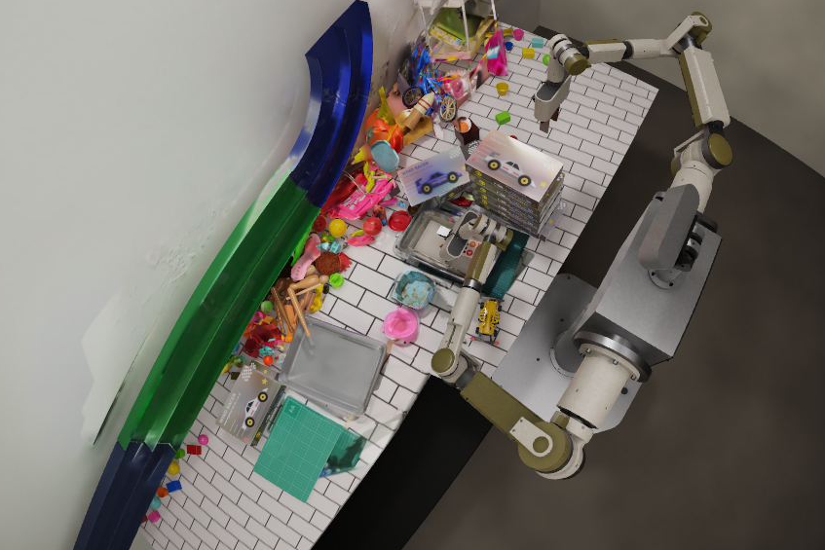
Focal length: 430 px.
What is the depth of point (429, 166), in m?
1.40
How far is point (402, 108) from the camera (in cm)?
163.1
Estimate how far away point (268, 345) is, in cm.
133.8
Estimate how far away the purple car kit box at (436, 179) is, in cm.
142.6
